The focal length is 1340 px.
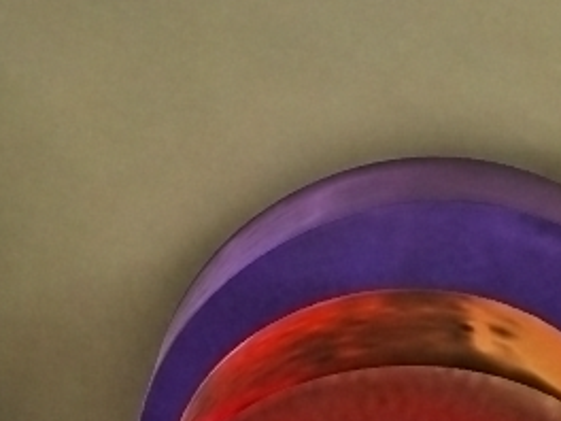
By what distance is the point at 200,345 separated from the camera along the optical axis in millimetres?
158

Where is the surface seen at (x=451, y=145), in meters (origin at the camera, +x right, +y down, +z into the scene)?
(0.021, -0.008, 0.166)

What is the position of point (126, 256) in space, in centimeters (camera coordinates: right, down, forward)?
(-2.0, 0.6, 17.5)

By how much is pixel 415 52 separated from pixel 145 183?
1.50 inches

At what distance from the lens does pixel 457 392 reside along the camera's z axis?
11.2cm

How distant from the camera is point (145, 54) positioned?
0.547 feet

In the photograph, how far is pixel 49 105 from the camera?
0.558 ft

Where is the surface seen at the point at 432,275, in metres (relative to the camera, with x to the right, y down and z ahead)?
(0.017, 0.007, 0.152)

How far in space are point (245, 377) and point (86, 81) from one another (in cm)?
6.1

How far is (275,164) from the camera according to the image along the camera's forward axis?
0.556 feet

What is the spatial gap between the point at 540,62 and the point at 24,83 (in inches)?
2.51

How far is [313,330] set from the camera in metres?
0.123

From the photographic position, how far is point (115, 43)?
0.167 metres

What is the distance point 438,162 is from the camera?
6.43 inches

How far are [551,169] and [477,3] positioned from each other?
0.023 meters

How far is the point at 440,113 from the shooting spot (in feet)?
0.542
